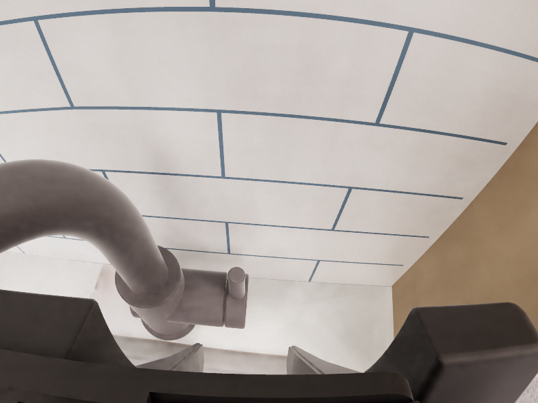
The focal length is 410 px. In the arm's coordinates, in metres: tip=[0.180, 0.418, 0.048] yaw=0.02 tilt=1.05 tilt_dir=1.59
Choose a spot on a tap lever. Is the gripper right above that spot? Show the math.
Tap lever: at (232, 298)
Where the gripper would land: (244, 371)
Offset right in the image: about -0.006 m
Offset up in the image: about 0.030 m
Image right, in the arm's axes = (cos(yaw), sin(yaw)) = (cos(0.02), sin(0.02)) = (1.000, 0.020)
Image up, in the arm's axes = (-sin(yaw), cos(yaw)) = (-0.020, 1.000)
Move = offset right * image right + offset up * image up = -0.006 * (1.000, 0.020) + 0.030 * (-0.020, 1.000) = (-0.007, 0.030) m
Target = tip + move = (0.180, 0.418) + (-0.007, 0.030) = (0.173, 0.448) m
Length of the move = sqrt((-0.007)^2 + 0.030^2) = 0.031 m
Lined up (within 0.02 m)? 0.031 >= 0.02, so no
